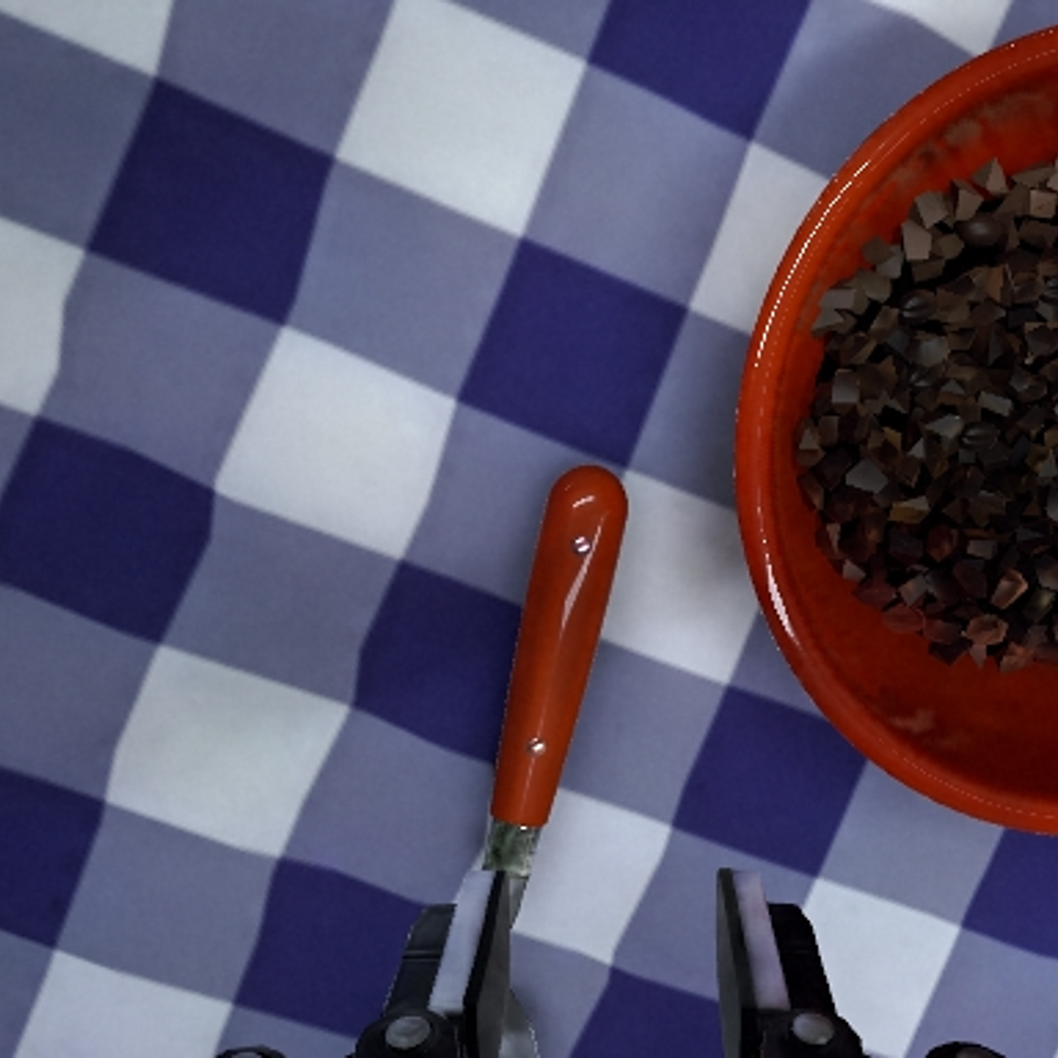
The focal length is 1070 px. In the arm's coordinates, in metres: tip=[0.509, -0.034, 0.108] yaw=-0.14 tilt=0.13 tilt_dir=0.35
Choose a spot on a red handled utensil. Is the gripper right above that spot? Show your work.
Red handled utensil: pixel (557, 646)
Where the gripper would land: (577, 728)
Gap right in the picture ≈ -0.006 m
Gap up in the picture ≈ 0.025 m
Picture right, in the arm's axes = (cos(yaw), sin(yaw)) = (cos(-0.14), sin(-0.14)) = (0.990, -0.140)
Picture up, in the arm's axes = (-sin(yaw), cos(yaw)) = (0.140, 0.990)
Move = gap right · picture right + gap up · picture up = -0.006 · (0.990, -0.140) + 0.025 · (0.140, 0.990) = (-0.002, 0.026) m
Target = tip + move = (0.509, -0.034) + (-0.002, 0.026) = (0.507, -0.008) m
Length of the move = √((-0.002)² + 0.026²) = 0.026 m
Lined up (within 0.02 m)? 0.026 ≥ 0.02, so no
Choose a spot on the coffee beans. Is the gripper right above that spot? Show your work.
Coffee beans: pixel (982, 582)
Where the gripper would land: (577, 728)
Gap right in the picture ≈ 0.093 m
Gap up in the picture ≈ 0.040 m
Picture right, in the arm's axes = (cos(yaw), sin(yaw)) = (cos(-0.14), sin(-0.14)) = (0.990, -0.140)
Picture up, in the arm's axes = (-sin(yaw), cos(yaw)) = (0.140, 0.990)
Move = gap right · picture right + gap up · picture up = 0.093 · (0.990, -0.140) + 0.040 · (0.140, 0.990) = (0.098, 0.027) m
Target = tip + move = (0.509, -0.034) + (0.098, 0.027) = (0.607, -0.007) m
Length of the move = √(0.098² + 0.027²) = 0.102 m
Lined up (within 0.02 m)? 0.102 ≥ 0.02, so no
